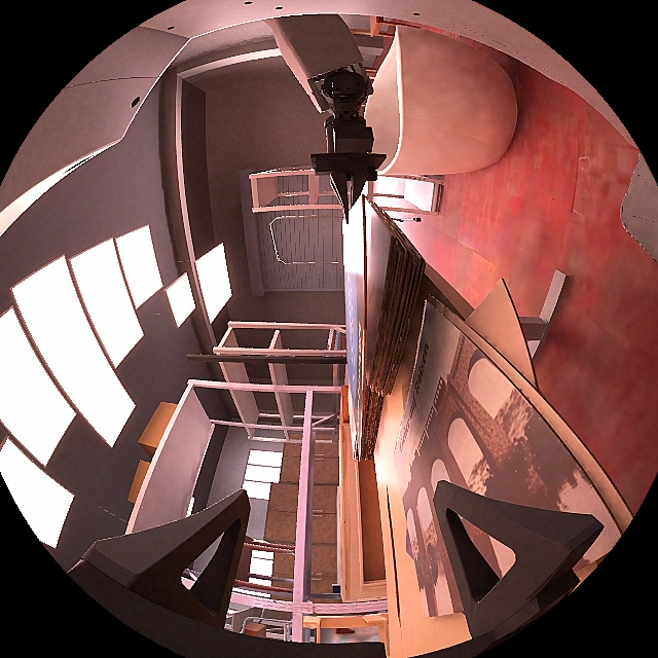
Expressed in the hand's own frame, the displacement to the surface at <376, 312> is 7.4 cm to the right, 7.7 cm up and 32.6 cm forward.
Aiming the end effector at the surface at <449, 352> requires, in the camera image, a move up.
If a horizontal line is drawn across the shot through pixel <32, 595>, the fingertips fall above it.
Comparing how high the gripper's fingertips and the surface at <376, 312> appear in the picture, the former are lower.
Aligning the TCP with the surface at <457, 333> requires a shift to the right.
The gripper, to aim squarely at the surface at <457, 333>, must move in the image up.
